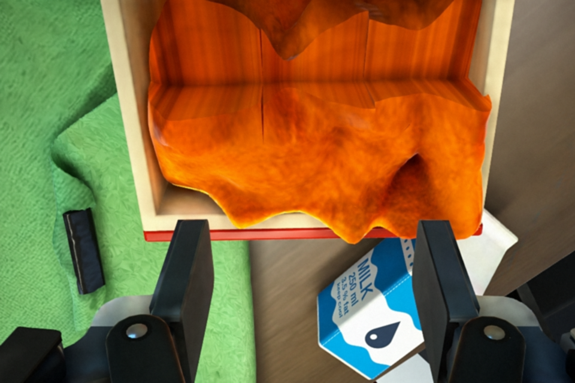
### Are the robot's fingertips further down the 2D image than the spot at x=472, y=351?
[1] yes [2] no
[2] no

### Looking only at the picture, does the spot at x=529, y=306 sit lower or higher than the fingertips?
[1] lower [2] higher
[1] lower

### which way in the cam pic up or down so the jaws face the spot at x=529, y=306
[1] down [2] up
[1] down

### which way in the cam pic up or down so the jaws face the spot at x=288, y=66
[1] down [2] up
[2] up

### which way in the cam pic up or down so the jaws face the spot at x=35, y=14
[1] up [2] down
[1] up

